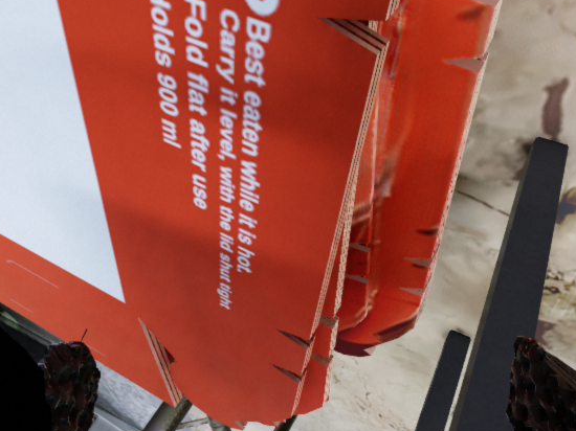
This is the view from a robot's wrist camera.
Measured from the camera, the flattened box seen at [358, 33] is 8.2 cm away.
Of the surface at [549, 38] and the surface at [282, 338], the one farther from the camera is the surface at [549, 38].
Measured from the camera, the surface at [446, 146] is 17.8 cm away.
